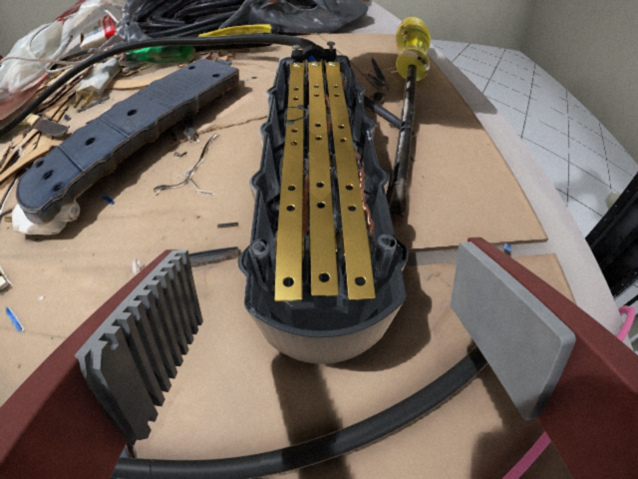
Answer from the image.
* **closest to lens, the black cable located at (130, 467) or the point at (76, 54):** black cable located at (130, 467)
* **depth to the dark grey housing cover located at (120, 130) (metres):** 0.163
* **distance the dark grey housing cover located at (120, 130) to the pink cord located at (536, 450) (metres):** 0.254
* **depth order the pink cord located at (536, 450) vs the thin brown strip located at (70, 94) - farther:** thin brown strip
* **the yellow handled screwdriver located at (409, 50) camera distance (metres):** 0.211
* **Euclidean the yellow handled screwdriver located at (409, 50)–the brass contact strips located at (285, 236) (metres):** 0.202
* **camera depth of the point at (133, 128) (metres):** 0.164
